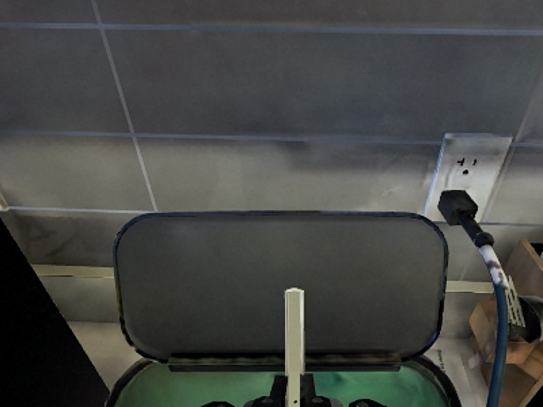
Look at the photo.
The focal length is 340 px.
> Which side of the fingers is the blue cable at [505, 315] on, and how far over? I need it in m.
right 0.169 meters
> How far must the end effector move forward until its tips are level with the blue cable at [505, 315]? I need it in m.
0.087 meters
